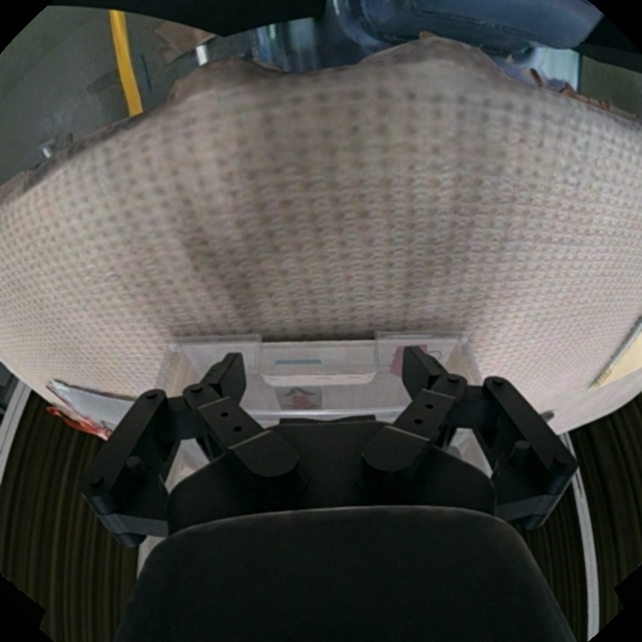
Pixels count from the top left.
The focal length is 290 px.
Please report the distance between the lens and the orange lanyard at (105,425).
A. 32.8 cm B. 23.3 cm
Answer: A.
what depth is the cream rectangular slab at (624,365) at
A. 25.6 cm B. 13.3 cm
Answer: A.
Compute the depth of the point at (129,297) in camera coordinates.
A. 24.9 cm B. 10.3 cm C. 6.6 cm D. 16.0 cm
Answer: D.
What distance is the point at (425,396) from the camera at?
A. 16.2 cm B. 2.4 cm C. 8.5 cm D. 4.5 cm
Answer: C.
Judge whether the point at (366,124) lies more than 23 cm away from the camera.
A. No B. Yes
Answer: A.
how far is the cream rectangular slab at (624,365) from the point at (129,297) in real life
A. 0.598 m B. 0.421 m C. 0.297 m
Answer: A.
